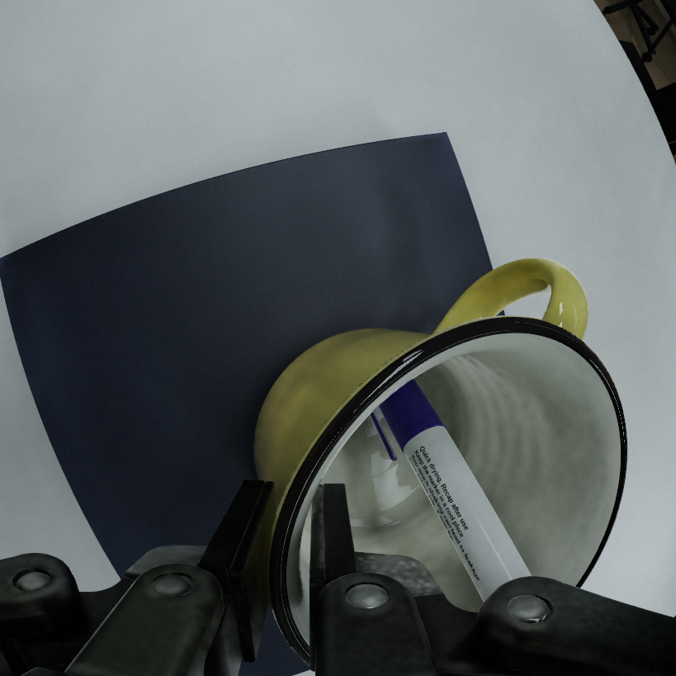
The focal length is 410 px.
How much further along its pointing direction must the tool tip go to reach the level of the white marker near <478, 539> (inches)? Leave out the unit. 0.2
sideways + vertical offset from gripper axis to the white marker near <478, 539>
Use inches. right 1.8 / down 0.4
